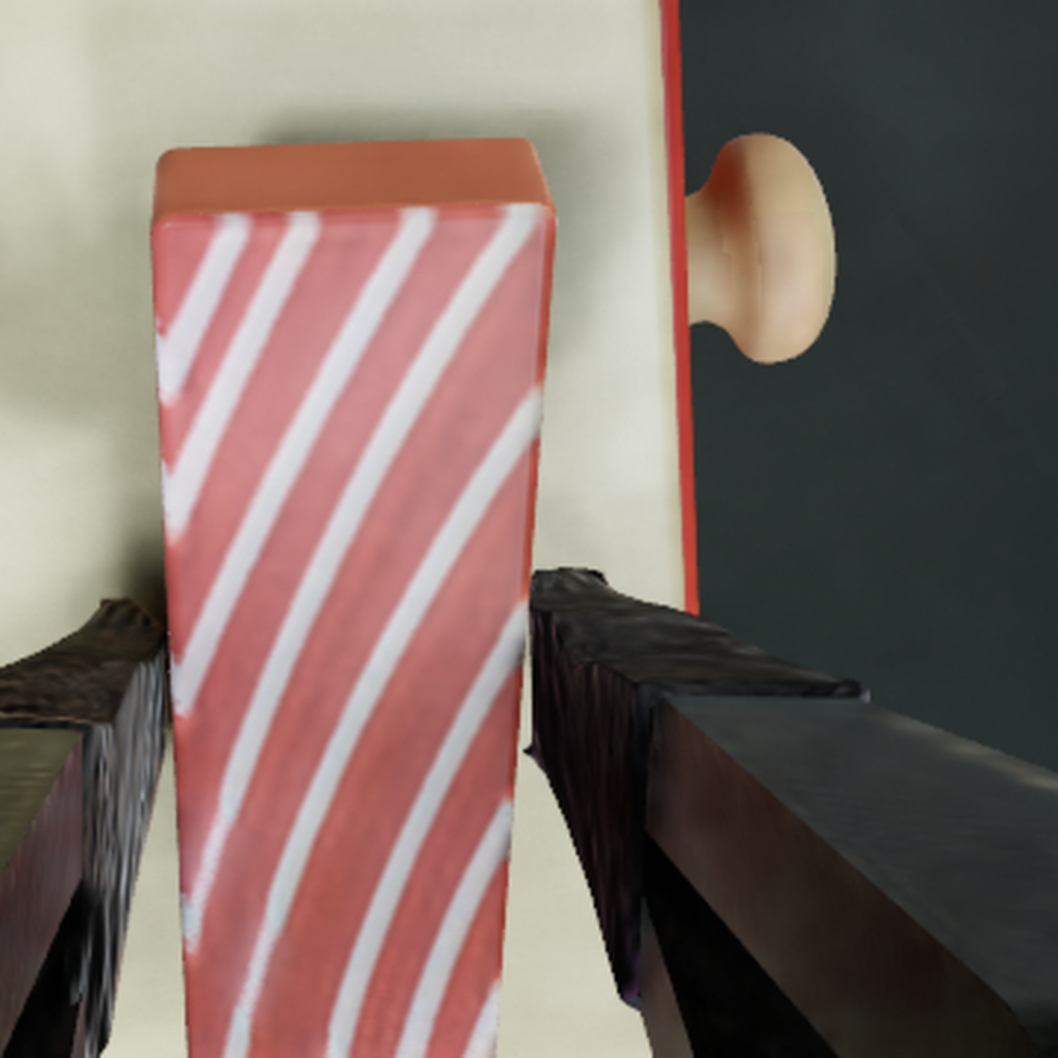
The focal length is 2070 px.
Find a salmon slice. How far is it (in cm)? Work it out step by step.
Position in the image: (342, 362)
Opposite edges: (168, 598), (528, 598)
Size in the image = 528 − 168 = 360 px
Physical size ≈ 2.4 cm
Depth = focal length × physical size / size in the image = 2070 × 2.4 / 360 = 13.8 cm
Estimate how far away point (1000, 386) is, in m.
0.292
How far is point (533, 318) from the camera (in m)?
0.126
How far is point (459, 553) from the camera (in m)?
0.136
